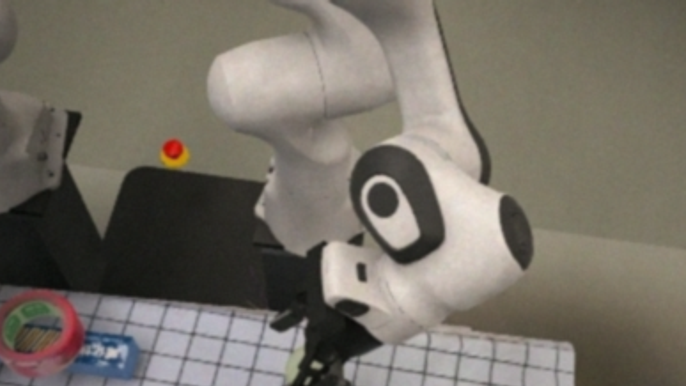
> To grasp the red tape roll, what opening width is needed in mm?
Around 107 mm
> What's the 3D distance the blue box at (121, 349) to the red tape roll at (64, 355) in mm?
Around 73 mm
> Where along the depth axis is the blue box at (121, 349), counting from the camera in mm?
Around 1075 mm
